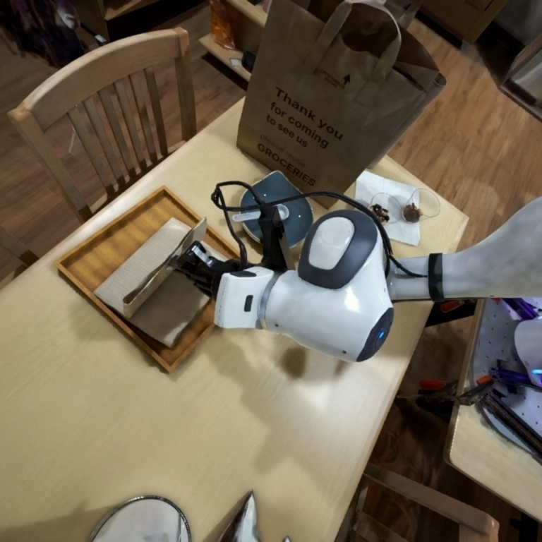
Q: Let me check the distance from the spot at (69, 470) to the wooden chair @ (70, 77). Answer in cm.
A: 73.9
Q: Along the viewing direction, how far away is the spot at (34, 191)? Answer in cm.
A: 139.8
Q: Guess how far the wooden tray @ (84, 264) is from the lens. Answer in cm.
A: 60.1
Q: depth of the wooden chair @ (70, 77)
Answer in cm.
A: 63.9
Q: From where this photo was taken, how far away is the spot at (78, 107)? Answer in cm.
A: 161.0
